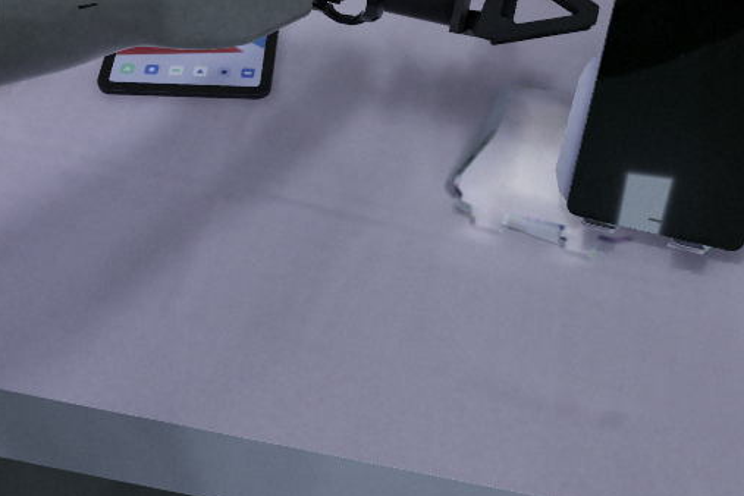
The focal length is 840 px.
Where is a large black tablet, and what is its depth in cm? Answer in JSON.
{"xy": [691, 131], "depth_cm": 62.6}
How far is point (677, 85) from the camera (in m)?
0.62
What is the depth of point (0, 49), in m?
0.41
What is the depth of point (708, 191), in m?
0.63
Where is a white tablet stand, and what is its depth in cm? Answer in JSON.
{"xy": [568, 159], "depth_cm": 64.0}
